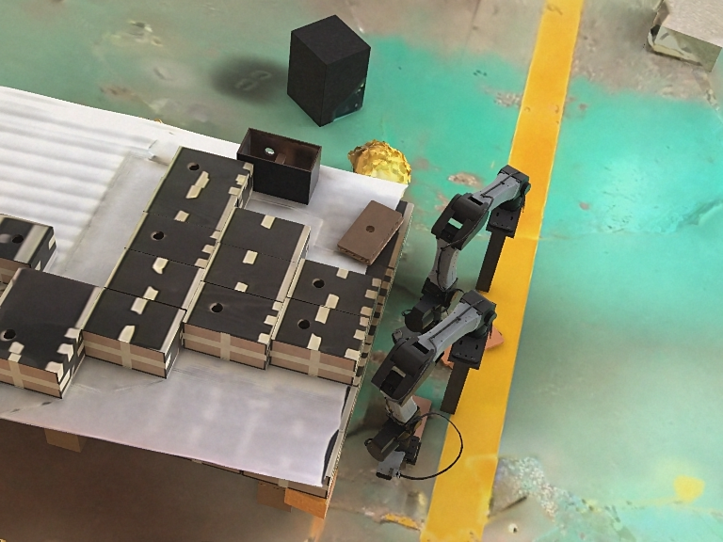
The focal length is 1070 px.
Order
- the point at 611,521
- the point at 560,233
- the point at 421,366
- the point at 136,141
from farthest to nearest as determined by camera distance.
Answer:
the point at 560,233
the point at 136,141
the point at 611,521
the point at 421,366

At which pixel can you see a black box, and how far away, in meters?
(320, 69), 3.445 meters

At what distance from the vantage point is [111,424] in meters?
2.51

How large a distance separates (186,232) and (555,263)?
1.20 metres

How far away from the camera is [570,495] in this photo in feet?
9.22

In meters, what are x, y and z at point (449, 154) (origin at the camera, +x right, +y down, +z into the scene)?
(0.297, -0.392, 3.593)

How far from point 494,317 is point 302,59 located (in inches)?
52.94

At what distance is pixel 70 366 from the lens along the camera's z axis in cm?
252.9

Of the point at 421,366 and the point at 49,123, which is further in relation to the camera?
the point at 49,123

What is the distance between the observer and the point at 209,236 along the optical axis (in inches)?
108.84

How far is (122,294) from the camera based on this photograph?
103.01 inches

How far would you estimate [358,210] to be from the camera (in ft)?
9.96

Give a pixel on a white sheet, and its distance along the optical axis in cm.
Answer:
[127,407], 254.1 cm

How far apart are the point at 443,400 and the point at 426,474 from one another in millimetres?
211

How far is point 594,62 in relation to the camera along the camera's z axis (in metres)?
4.00

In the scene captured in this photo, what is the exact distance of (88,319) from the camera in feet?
8.39

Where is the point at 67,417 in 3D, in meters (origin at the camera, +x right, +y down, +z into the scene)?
(-0.691, 0.344, 2.507)

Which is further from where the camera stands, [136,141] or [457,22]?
[457,22]

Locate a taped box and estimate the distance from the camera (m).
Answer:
(140, 266), 2.677 m

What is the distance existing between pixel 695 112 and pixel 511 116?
2.282 feet

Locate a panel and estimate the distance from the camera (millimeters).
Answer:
(360, 238), 2941 millimeters
